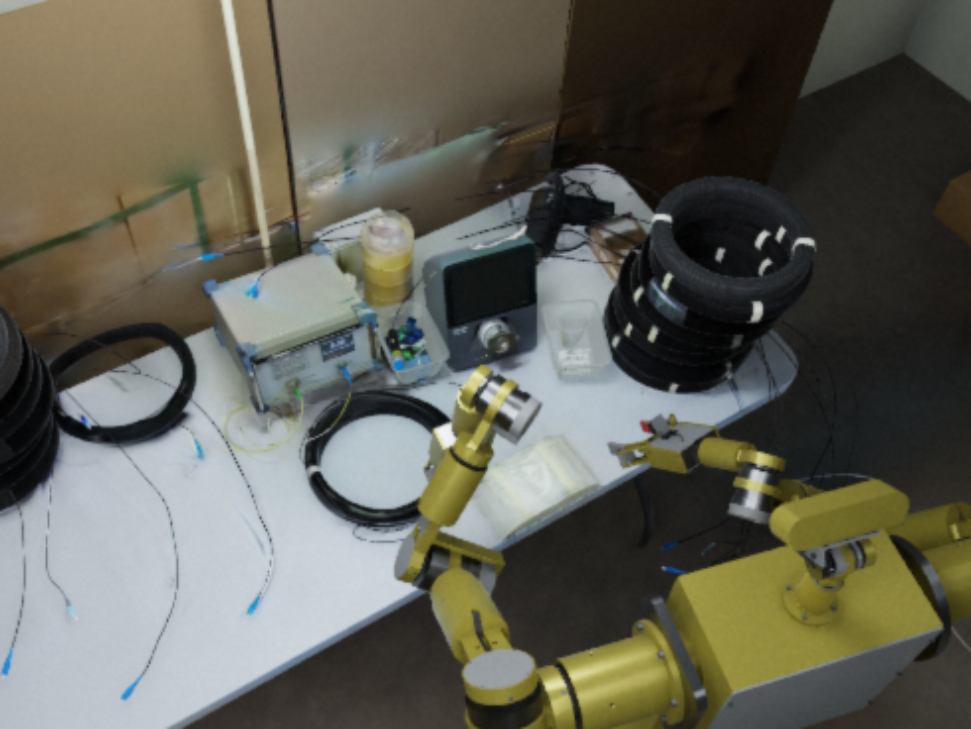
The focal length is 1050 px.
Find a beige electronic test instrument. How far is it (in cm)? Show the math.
Pixel: (310, 325)
Edge pixels: (237, 370), (366, 301)
Apparent span = sqrt((366 - 237)**2 + (370 - 301)**2) = 146 px
Actual span ~ 28.7 cm
Depth = focal length * actual span / apparent span = 1050 * 28.7 / 146 = 206.4 cm
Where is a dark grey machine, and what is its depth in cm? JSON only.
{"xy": [488, 286], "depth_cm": 209.4}
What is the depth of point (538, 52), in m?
2.301
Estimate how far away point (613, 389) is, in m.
2.197
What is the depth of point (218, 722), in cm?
250.9
